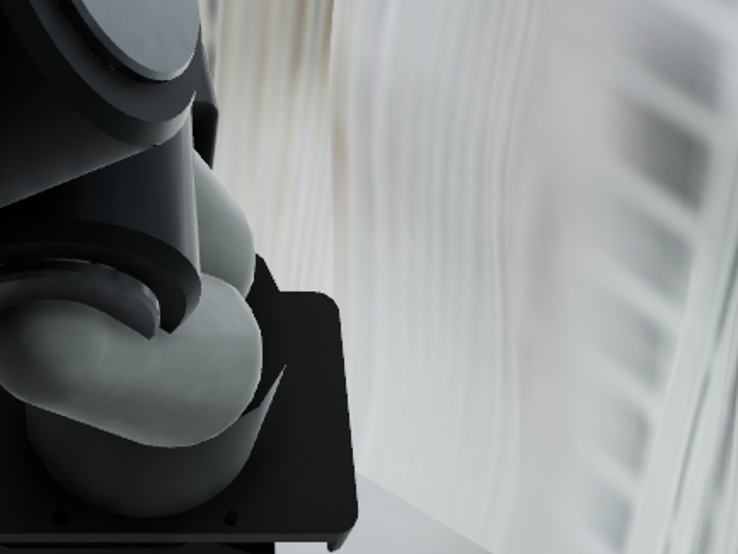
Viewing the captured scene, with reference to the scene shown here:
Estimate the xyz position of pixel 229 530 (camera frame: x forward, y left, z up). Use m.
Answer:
(0.446, 0.033, -0.060)

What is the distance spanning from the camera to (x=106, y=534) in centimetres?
43.9

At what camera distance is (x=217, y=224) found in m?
0.40

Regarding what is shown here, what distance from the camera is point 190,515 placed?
44.6 cm

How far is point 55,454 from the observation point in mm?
432

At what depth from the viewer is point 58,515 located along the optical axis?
0.44 metres

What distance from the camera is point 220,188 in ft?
1.34

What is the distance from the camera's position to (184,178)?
358 mm

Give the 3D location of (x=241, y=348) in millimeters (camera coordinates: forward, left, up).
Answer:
(394, 26, -15)

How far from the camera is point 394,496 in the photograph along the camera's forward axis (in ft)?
2.14

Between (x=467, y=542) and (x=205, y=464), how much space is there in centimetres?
22.8

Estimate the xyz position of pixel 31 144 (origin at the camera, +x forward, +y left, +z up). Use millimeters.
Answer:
(292, 52, 21)

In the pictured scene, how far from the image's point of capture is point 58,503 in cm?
44.0
